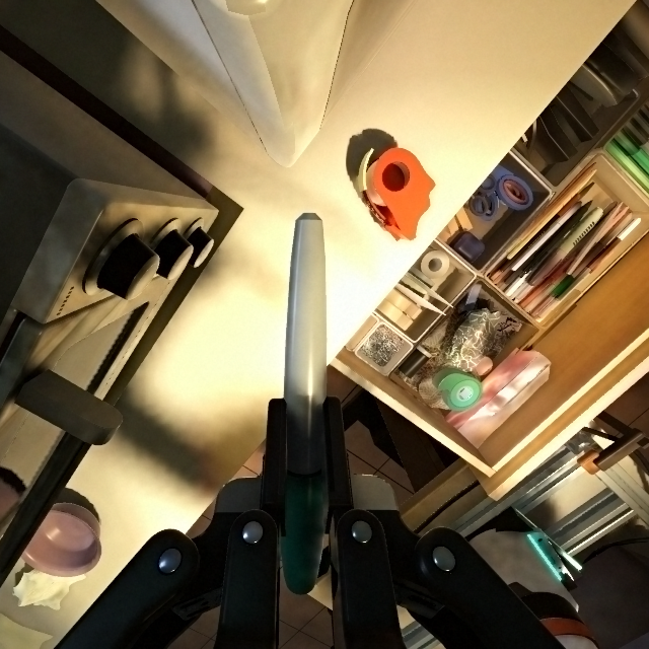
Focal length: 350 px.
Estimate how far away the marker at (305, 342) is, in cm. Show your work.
True size: about 8.6 cm
Opposite edges: (302, 474), (308, 213)
Size in pixels = sqrt((308 - 302)^2 + (474 - 213)^2) = 261 px
Distance from the camera = focal length * true size / size in pixels = 350 * 8.6 / 261 = 11.5 cm
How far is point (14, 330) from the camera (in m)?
0.163
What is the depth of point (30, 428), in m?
0.253
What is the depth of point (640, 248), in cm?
58.2
